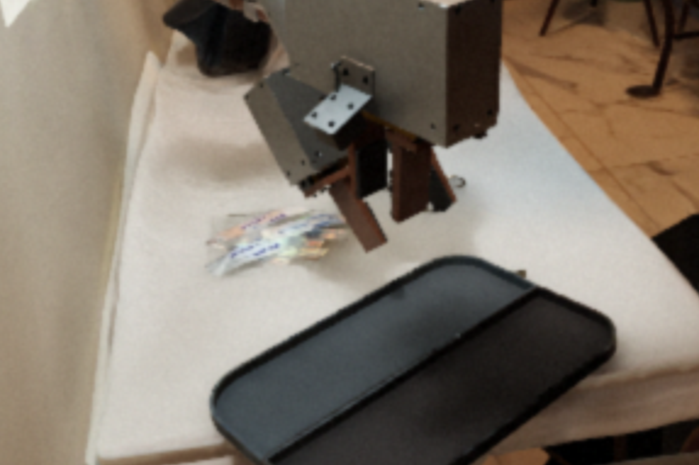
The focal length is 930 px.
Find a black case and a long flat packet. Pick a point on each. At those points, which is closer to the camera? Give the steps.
Black case: pixel (420, 398), depth ≈ 63.8 cm
Long flat packet: pixel (254, 249), depth ≈ 83.6 cm
Comparison: 63.8 < 83.6
Answer: black case
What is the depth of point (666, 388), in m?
0.660
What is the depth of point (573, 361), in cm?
65.6
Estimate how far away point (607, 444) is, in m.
1.215
